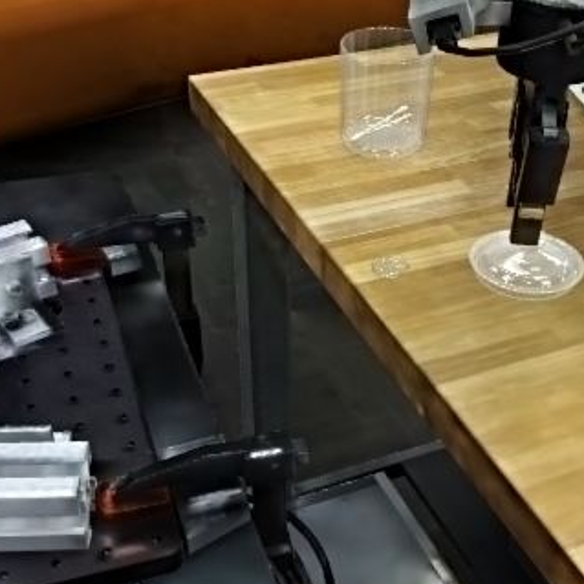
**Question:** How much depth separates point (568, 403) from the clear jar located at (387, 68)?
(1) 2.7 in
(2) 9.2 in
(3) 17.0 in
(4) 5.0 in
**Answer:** (2) 9.2 in

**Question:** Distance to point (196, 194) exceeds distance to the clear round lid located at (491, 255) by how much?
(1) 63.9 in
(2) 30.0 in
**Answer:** (1) 63.9 in

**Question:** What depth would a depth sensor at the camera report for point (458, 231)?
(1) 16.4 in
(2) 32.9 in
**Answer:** (2) 32.9 in

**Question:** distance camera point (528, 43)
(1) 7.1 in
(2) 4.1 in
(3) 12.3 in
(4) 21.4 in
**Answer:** (4) 21.4 in

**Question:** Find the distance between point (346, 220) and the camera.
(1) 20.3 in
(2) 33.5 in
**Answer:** (2) 33.5 in

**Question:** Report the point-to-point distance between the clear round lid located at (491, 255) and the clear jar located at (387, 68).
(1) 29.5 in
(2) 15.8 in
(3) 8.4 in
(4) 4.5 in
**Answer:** (3) 8.4 in

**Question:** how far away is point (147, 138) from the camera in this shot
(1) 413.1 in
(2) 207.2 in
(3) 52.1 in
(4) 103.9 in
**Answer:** (4) 103.9 in

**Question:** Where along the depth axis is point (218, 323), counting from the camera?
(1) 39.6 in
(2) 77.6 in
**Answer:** (2) 77.6 in

